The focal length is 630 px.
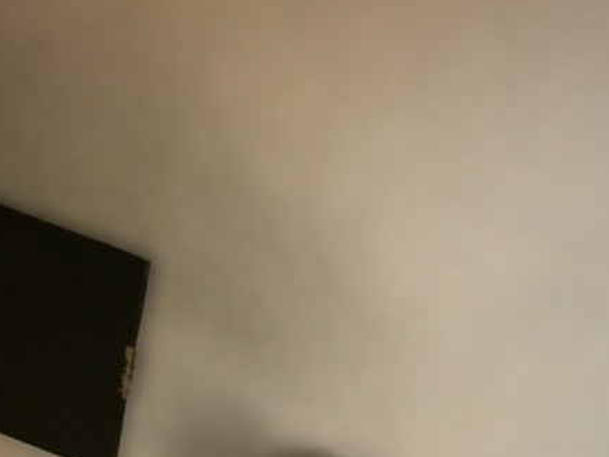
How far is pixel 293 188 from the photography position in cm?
25.2

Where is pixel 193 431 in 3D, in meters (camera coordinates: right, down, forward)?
(-0.047, 0.086, 0.262)

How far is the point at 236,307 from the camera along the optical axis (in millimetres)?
258

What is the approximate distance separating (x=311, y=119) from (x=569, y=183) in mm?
98

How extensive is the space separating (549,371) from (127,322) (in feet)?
0.561

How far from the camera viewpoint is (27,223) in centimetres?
29.3

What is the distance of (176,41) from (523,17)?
0.140 meters

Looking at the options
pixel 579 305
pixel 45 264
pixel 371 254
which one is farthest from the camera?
pixel 45 264

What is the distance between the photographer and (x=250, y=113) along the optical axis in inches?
10.26

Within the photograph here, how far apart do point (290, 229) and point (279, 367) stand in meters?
0.055

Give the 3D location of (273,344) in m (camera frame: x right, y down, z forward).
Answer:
(-0.012, 0.047, 0.251)

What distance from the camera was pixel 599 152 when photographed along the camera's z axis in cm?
21.4

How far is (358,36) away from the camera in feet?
0.808

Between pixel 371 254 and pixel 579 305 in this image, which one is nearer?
pixel 579 305

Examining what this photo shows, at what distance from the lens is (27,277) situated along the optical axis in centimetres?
29.2

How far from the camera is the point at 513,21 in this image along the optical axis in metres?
0.226

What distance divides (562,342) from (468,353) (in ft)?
0.103

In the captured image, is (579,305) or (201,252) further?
(201,252)

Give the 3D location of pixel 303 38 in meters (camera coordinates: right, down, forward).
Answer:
(-0.001, -0.074, 0.254)

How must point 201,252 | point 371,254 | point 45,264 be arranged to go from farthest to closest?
1. point 45,264
2. point 201,252
3. point 371,254

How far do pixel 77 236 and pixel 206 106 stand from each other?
0.272 feet

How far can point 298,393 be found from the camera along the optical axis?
0.246 meters
